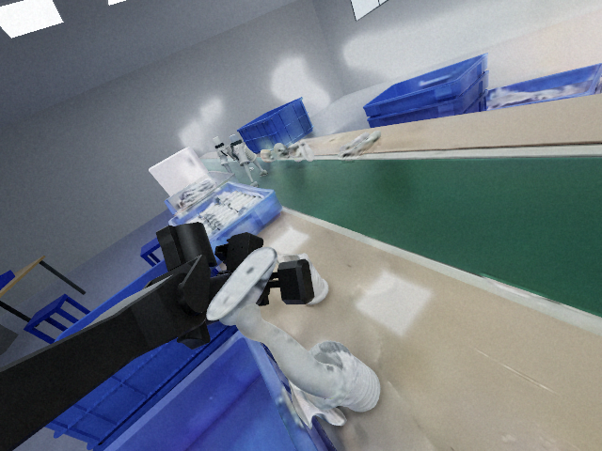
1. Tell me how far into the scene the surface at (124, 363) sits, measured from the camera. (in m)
0.160 metres
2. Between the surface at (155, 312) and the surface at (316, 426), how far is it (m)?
0.344 metres
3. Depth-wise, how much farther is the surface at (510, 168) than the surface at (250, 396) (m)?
0.097 metres
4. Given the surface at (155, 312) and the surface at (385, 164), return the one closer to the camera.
the surface at (155, 312)
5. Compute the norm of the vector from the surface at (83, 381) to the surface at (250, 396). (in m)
0.427 metres
